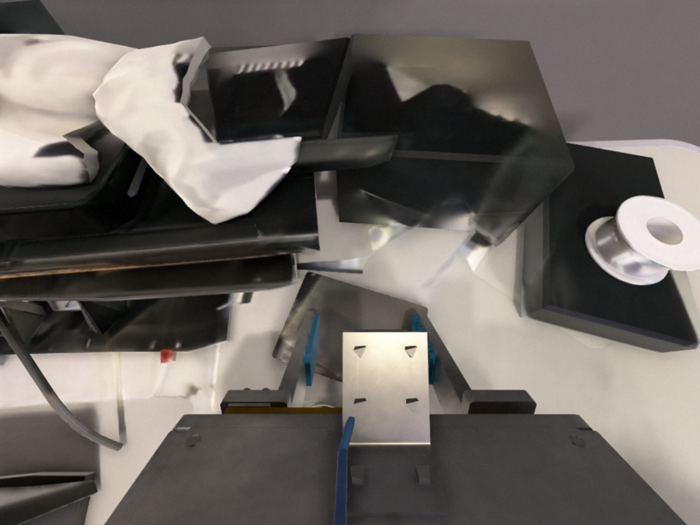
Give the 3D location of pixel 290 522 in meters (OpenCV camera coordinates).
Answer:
(-0.015, 0.064, 0.066)

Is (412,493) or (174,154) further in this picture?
(174,154)

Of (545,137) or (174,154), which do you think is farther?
(545,137)

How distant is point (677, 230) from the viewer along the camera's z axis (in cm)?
18.0

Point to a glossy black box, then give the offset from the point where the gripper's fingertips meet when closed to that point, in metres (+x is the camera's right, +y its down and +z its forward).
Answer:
(454, 106), offset (0.063, -0.156, -0.002)

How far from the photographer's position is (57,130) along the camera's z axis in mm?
136

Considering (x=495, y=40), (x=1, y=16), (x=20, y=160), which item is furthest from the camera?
(x=495, y=40)

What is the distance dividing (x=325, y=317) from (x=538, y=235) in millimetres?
184

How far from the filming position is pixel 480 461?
0.080 m

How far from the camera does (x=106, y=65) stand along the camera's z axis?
0.487 feet

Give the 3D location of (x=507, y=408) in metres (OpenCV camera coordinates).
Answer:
(0.062, 0.058, 0.106)

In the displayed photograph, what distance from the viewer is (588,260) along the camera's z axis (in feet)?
0.655

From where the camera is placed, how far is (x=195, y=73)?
0.152 m

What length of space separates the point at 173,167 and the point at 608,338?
12.23 inches

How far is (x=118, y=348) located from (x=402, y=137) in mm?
252

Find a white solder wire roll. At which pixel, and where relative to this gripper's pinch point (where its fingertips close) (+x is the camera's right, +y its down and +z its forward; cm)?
[634,234], offset (17.7, -6.4, -1.5)

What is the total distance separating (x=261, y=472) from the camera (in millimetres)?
77

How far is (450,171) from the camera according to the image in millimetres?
181

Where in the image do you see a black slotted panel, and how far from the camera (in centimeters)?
(310, 91), 17.3 centimeters

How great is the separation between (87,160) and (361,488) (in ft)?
0.638
